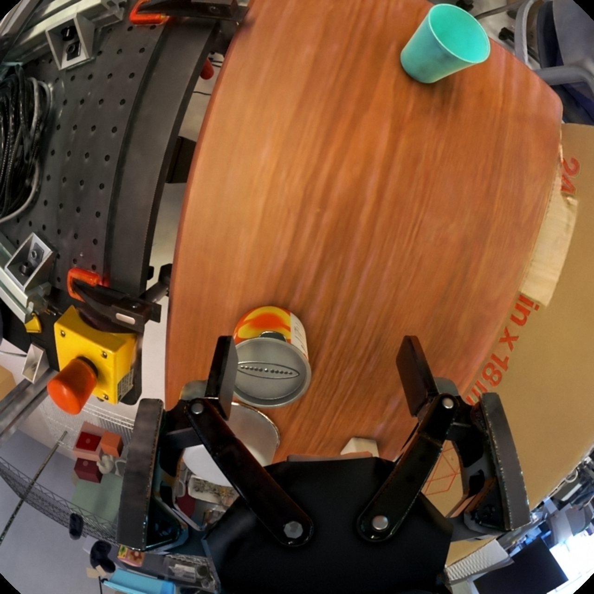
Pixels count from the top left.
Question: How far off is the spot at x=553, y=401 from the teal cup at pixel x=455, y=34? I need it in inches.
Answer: Approximately 13.8 in.

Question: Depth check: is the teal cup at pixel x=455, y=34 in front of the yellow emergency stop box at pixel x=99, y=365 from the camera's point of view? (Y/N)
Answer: Y

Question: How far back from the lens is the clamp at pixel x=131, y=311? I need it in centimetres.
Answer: Approximately 19.6 cm.

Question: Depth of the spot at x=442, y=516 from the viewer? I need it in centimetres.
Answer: I'd estimate 6.4 cm.

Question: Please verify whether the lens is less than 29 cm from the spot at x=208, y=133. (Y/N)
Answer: Y

